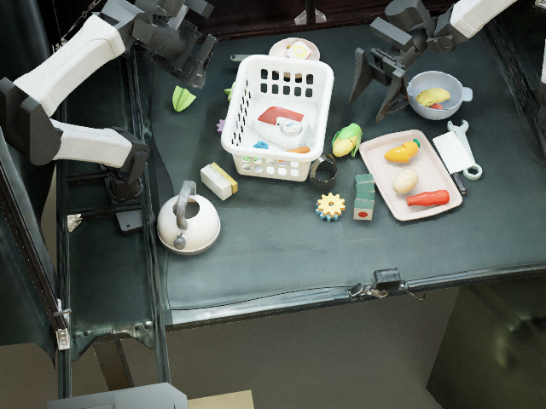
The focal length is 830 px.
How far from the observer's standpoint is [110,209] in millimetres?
1648

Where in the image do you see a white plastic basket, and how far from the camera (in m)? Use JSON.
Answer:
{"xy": [292, 168], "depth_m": 1.657}

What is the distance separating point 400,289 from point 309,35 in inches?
28.53

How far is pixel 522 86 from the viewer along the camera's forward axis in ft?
6.059

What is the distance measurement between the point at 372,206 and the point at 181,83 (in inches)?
21.91

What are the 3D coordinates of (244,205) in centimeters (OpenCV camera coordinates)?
(-5.8, 0.3, 166.9)

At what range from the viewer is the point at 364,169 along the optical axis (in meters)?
1.725

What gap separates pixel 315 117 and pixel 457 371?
2.370 feet

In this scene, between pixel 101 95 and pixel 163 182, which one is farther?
pixel 101 95

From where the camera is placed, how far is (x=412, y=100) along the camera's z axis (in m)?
1.776

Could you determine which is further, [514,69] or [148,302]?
[514,69]

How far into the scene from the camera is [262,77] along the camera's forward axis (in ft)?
6.204

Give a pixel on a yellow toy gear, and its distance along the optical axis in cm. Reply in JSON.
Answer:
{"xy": [335, 210], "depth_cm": 163.8}

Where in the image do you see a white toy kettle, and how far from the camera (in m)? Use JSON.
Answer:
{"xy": [197, 227], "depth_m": 1.561}

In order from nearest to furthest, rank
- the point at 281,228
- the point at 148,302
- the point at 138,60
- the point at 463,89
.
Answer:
the point at 148,302
the point at 281,228
the point at 463,89
the point at 138,60

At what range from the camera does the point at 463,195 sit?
5.525ft

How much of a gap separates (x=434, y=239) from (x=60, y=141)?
0.732 metres

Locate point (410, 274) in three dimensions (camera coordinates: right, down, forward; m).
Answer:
(0.261, 0.133, 1.569)

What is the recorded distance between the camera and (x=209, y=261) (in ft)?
5.210

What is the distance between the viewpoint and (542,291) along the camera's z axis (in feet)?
5.680
